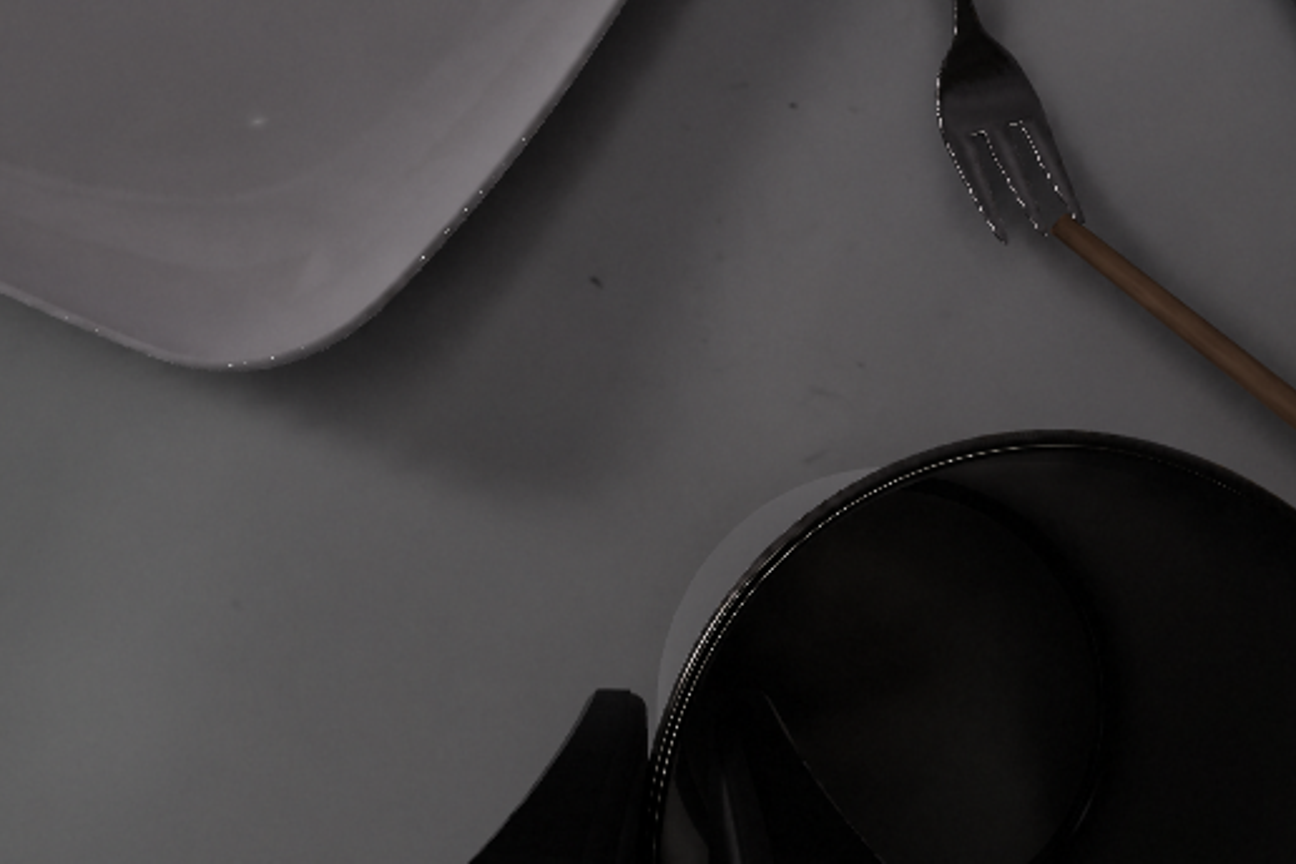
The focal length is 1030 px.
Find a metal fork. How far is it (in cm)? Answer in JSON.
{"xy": [985, 79], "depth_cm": 23.6}
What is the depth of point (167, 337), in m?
0.20
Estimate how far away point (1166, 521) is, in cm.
12.4
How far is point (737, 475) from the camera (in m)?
0.23
